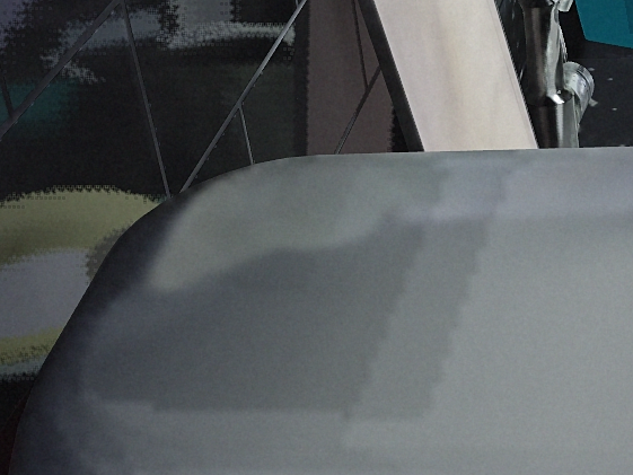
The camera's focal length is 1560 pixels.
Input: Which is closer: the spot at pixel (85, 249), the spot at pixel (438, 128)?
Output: spot at pixel (85, 249)
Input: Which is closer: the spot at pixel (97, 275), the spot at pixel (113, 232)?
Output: spot at pixel (97, 275)
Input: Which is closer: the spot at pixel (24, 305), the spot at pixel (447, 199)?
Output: spot at pixel (447, 199)
